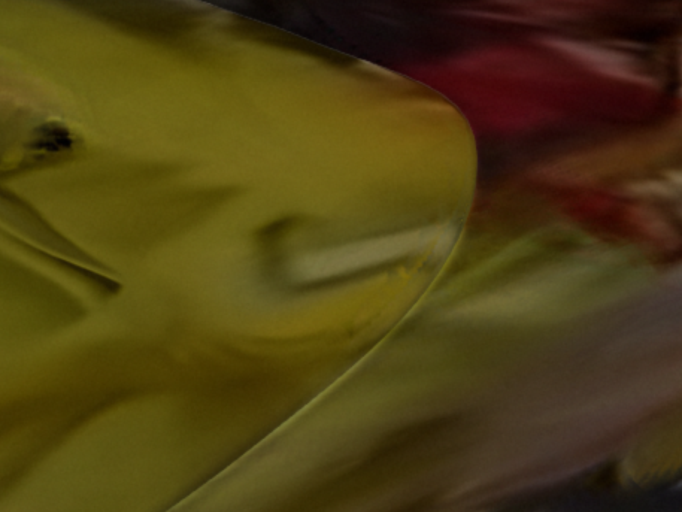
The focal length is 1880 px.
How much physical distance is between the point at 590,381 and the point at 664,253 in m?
0.068

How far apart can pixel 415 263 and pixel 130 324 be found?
0.130 m

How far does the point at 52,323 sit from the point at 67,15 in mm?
188

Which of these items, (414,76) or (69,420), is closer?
(69,420)

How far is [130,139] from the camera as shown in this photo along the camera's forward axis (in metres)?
0.739

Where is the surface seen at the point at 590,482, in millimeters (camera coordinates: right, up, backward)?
(93, -85, -707)

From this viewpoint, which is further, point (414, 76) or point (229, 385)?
point (414, 76)

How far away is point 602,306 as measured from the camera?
747mm

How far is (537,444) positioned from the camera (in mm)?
712

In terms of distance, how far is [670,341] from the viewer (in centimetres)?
74.3

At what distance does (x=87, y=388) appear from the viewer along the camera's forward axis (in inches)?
25.25

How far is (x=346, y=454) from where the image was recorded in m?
0.696

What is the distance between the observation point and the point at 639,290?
2.470ft

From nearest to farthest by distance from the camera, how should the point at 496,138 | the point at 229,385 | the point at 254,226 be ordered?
the point at 229,385 < the point at 254,226 < the point at 496,138

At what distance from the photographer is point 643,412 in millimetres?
725

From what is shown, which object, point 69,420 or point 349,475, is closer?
point 69,420

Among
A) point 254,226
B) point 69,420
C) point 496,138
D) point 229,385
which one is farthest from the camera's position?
point 496,138

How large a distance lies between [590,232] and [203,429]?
18.9 cm

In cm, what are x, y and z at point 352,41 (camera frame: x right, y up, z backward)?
(0.5, 9.2, -80.7)

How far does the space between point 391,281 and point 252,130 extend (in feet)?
0.276

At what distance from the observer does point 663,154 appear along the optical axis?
78.0 centimetres

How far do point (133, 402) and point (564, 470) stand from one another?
168mm

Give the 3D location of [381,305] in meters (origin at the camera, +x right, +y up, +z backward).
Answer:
(0.015, -0.019, -0.726)
